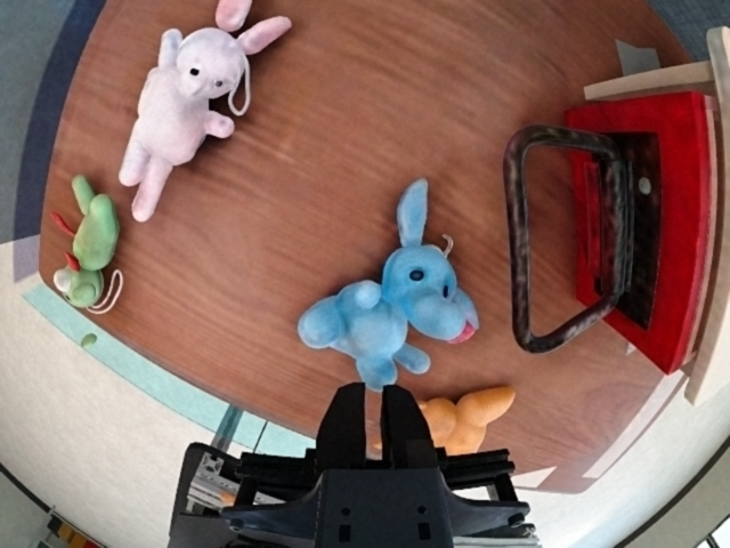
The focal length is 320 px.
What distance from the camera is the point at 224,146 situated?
140mm

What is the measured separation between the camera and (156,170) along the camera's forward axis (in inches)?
4.50

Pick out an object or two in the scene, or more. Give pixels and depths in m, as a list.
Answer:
- green stuffed toy (103,223): 0.130 m
- pink stuffed toy (189,90): 0.106 m
- red drawer (626,145): 0.095 m

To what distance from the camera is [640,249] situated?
102 mm

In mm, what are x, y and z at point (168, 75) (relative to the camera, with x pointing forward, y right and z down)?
(104, -86, -86)

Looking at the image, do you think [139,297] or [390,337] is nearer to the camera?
[390,337]

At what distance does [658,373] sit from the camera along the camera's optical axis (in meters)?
0.197

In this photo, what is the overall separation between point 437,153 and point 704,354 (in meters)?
0.152

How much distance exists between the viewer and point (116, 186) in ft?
0.471

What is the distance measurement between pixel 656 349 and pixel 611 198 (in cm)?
7.0

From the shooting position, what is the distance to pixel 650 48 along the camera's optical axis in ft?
0.370

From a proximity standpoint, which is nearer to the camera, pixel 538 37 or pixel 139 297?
pixel 538 37

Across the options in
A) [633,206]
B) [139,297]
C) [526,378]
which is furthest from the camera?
[526,378]

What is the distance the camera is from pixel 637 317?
4.34 inches

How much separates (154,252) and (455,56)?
0.191 m

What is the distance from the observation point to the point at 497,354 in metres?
0.180

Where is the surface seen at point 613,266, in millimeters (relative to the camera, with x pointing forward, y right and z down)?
(114, 110, -3)

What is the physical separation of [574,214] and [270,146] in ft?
0.540
